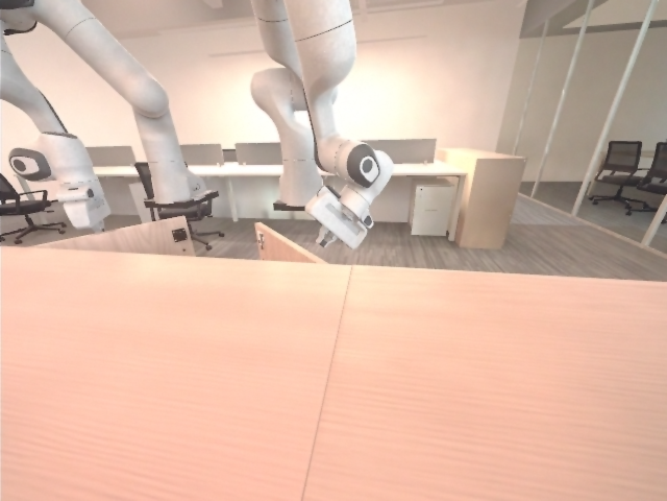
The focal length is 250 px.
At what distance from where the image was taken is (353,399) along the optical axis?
9.23 inches

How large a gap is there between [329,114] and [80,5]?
74.4cm

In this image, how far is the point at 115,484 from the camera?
181mm

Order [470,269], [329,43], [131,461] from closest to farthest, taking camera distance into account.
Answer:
1. [131,461]
2. [329,43]
3. [470,269]

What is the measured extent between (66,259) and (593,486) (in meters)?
0.836

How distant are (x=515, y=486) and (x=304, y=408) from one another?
0.161 metres

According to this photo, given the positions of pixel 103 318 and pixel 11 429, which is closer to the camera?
pixel 11 429

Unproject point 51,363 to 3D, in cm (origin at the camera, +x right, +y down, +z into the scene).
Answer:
(-31.3, 12.6, 28.1)

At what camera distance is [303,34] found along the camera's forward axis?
0.428 metres

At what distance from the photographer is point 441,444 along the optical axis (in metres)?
0.199

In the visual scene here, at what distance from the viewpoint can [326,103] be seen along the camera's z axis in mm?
594

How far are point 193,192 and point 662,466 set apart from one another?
45.60 inches

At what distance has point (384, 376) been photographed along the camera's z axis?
25.6cm

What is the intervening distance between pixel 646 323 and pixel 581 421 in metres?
0.217

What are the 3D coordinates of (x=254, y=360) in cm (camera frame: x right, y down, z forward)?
(-8.6, 12.1, 27.8)

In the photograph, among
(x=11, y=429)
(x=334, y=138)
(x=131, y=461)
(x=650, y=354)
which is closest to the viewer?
(x=131, y=461)

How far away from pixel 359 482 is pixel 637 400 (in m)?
0.260

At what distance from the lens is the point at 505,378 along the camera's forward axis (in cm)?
25.0

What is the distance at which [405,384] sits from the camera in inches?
9.72

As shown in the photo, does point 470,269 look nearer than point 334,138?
No

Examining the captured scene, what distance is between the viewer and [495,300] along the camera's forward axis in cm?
36.7

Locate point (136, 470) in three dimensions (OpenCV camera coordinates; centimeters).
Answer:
(-14.7, 16.3, 18.8)

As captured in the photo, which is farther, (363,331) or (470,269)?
(470,269)
